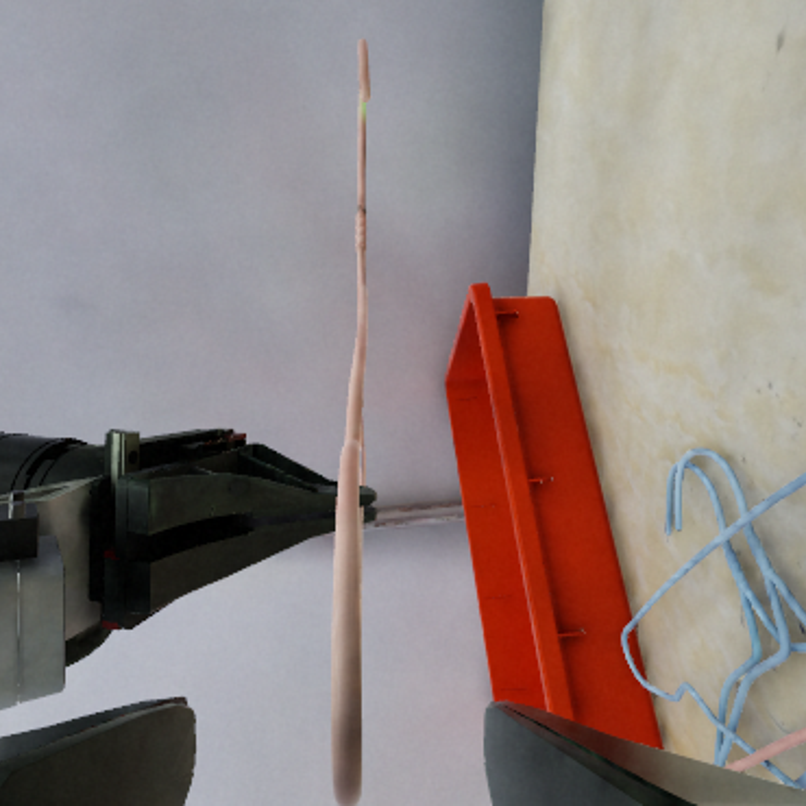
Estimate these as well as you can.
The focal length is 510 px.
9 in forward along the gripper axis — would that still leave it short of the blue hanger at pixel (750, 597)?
no
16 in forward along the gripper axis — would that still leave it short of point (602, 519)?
no
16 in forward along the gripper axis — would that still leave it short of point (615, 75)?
no
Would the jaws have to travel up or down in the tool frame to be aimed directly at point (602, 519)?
Shift down.
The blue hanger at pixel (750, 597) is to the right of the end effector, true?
yes
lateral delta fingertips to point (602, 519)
Something like 0.199 m to the right.
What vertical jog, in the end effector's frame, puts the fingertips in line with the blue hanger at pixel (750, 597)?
Shift 0.094 m down.
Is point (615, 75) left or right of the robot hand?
It's right for point (615, 75).
